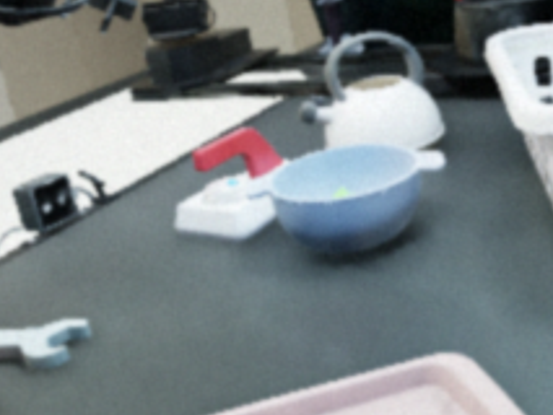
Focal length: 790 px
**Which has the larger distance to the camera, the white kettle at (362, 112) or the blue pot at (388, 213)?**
the white kettle

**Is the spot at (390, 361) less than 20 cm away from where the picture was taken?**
no

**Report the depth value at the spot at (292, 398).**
43.1 cm

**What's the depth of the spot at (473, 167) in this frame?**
71.3 cm

